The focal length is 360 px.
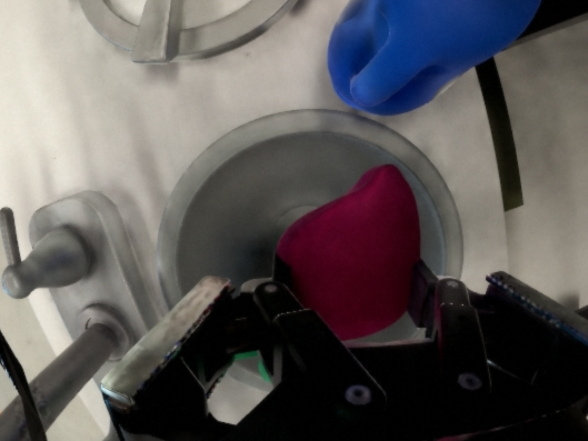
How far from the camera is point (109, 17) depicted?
140 millimetres

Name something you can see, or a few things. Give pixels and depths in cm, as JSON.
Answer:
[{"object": "pink beet toy", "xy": [380, 238], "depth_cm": 13.6}, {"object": "tap knob", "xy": [21, 278], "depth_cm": 11.6}, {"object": "blue detergent bottle", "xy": [382, 49], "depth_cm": 8.1}]

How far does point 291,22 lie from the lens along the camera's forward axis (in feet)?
0.50

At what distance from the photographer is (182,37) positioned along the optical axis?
143 mm

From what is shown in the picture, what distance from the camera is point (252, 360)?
0.676ft

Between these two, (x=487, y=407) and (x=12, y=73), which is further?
(x=12, y=73)

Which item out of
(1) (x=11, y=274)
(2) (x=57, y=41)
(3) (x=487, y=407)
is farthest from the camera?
(2) (x=57, y=41)

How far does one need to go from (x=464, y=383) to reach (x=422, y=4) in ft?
0.27

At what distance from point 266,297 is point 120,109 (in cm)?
12.5

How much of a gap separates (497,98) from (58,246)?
0.60 m

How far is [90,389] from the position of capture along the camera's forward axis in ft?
0.67

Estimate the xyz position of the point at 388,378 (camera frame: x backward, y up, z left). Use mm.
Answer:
(-79, -38, -23)

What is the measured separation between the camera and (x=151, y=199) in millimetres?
173

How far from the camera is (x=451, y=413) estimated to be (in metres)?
0.07

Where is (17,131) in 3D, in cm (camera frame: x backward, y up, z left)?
(-16.4, 5.2, 16.6)

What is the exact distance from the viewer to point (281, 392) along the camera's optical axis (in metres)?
0.08

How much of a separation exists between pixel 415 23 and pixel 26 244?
235mm

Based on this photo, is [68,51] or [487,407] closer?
[487,407]
